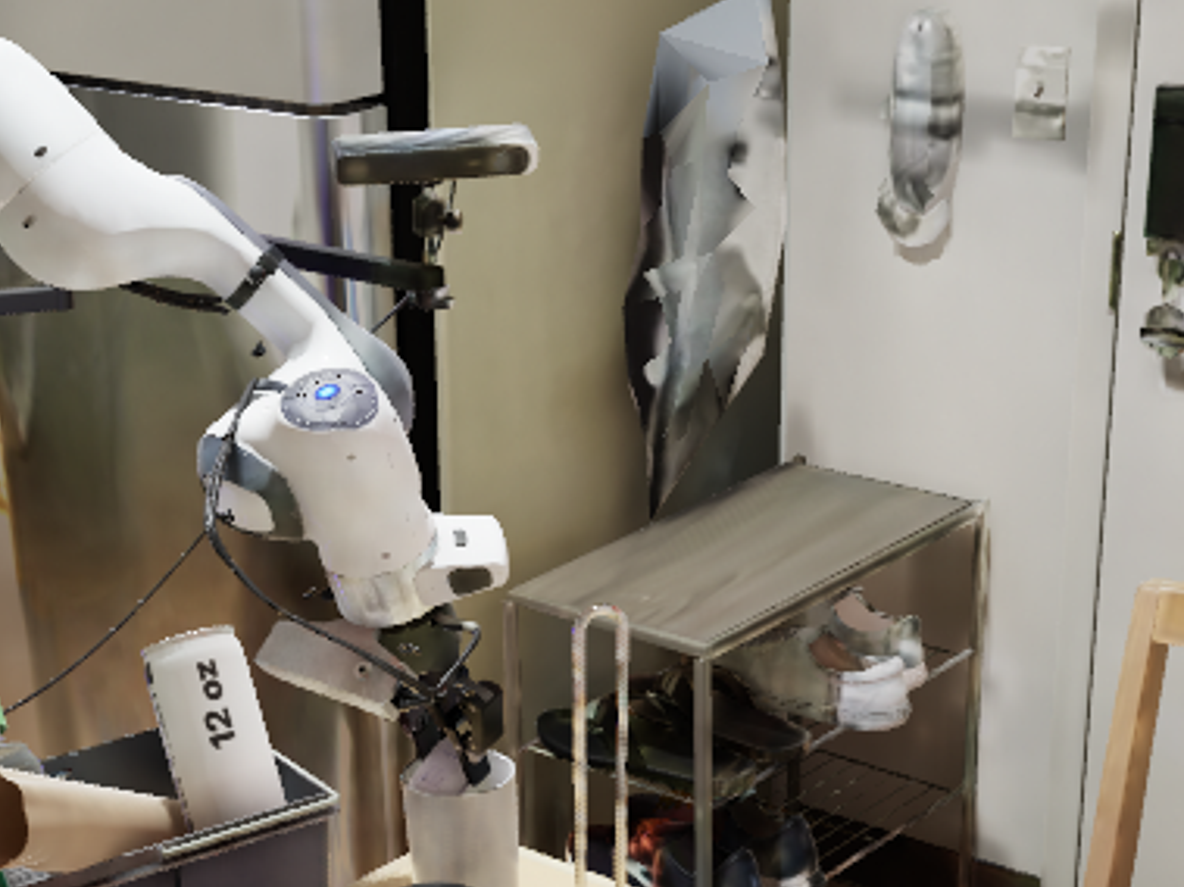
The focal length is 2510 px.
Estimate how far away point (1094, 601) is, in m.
3.222
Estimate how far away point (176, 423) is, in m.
3.054
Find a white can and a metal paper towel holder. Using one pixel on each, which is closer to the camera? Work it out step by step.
White can: at (235, 779), depth ≈ 139.2 cm
Metal paper towel holder: at (579, 726), depth ≈ 179.1 cm
Depths: 139.2 < 179.1
Closer to the camera: white can
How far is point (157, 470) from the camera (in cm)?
310.8
